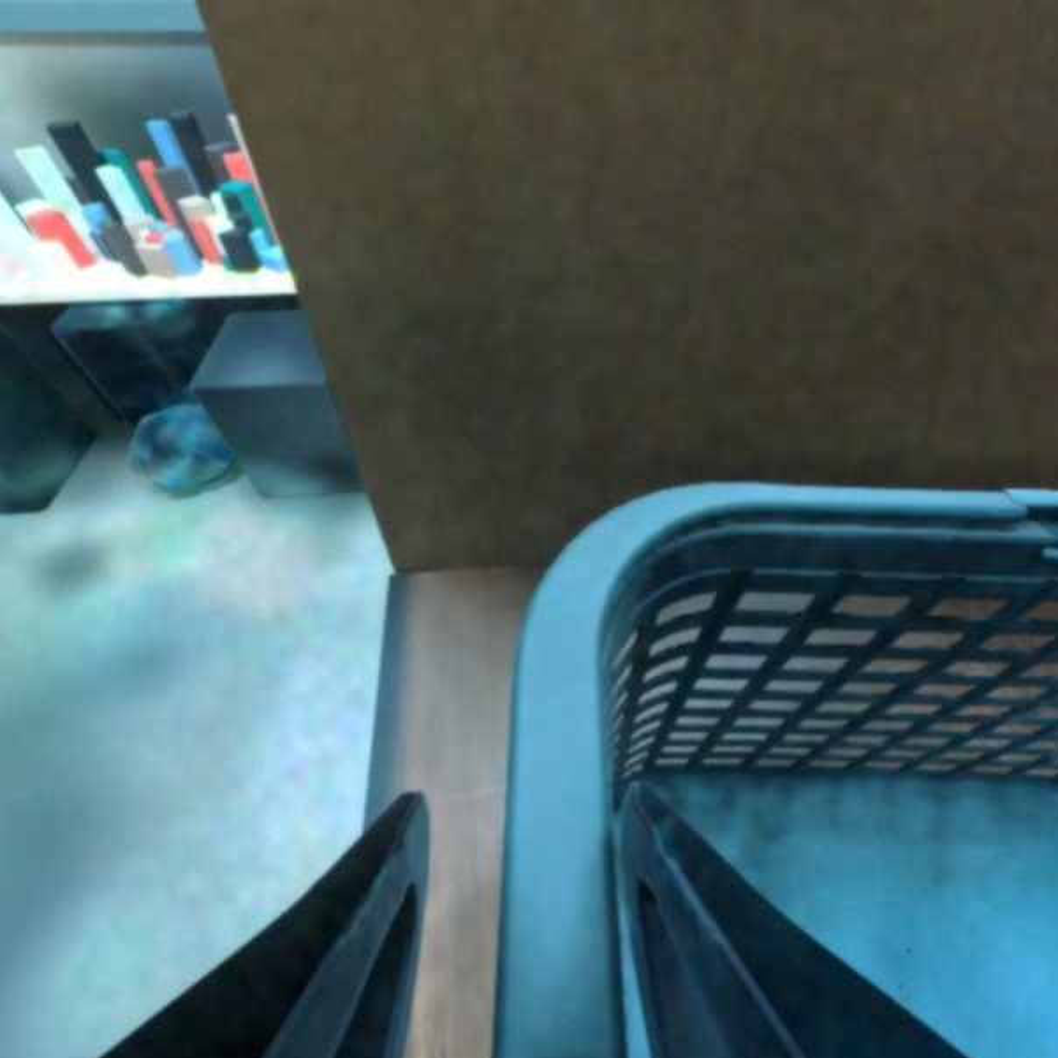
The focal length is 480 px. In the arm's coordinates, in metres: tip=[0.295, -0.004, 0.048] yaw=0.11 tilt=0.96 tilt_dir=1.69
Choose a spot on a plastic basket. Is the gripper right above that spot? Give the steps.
Plastic basket: pixel (963, 861)
Going straight down, the gripper lands at: (527, 819)
Error right in the picture ≈ 0.282 m
Error up in the picture ≈ 0.012 m, ignoring height (the point only appears below the landing spot because of the viewpoint)
Picture right, in the arm's axes = (cos(yaw), sin(yaw)) = (cos(0.11), sin(0.11)) = (0.994, 0.110)
Picture up, in the arm's axes = (-sin(yaw), cos(yaw)) = (-0.110, 0.994)
Move = error right * picture right + error up * picture up = 0.282 * (0.994, 0.110) + 0.012 * (-0.110, 0.994) = (0.279, 0.043) m
New position = tip + move = (0.295, -0.004) + (0.279, 0.043) = (0.574, 0.039) m
Length of the move = sqrt(0.279^2 + 0.043^2) = 0.282 m
Lined up (within 0.02 m)? 0.282 >= 0.02, so no
